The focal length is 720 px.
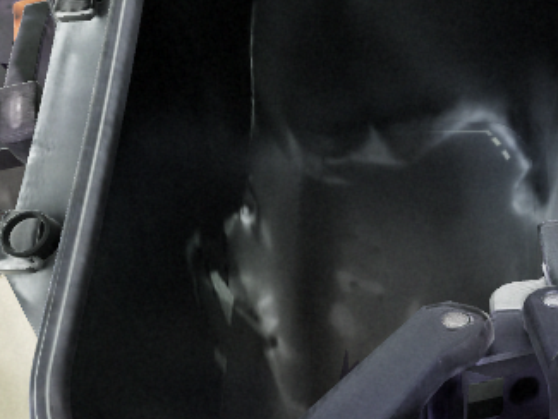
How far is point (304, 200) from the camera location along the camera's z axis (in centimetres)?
32.1

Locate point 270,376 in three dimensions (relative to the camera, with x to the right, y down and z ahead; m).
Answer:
(-0.001, 0.061, 0.268)

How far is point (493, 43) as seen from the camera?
278 mm

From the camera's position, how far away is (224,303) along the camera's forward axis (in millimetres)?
234

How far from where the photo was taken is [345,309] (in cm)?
31.3

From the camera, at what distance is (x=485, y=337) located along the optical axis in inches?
4.44

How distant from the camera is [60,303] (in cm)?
16.1

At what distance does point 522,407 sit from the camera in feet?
0.387

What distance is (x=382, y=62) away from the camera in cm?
30.1

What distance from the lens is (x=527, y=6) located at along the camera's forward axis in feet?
0.813

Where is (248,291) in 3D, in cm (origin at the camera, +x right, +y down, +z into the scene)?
(-0.8, 2.8, 25.4)
